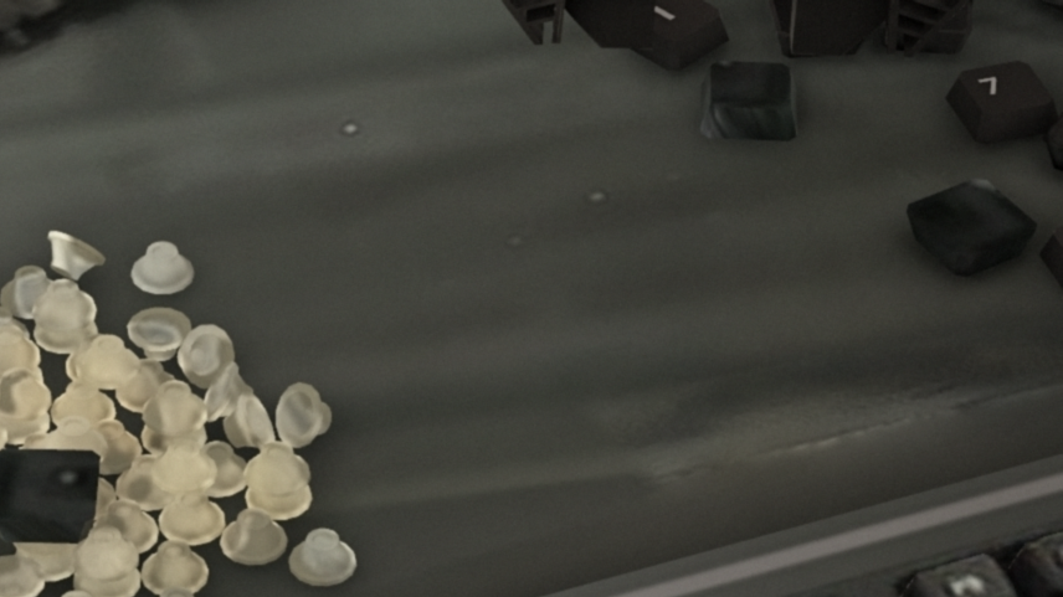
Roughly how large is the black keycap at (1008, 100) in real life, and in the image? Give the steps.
Real span ≈ 1.7 cm
Edge pixels: (955, 111), (1049, 93)
Apparent span = √((1049 − 955)² + (111 − 93)²) = 96 px
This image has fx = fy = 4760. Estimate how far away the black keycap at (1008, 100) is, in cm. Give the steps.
Distance = focal length × real span / apparent span = 4760 × 1.7 / 96 = 84.3 cm
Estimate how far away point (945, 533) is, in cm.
74.9
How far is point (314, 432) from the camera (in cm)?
78.4
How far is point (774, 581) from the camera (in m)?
0.741
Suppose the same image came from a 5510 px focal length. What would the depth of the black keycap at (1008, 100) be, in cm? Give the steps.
Distance = focal length × real span / apparent span = 5510 × 1.7 / 96 = 97.6 cm
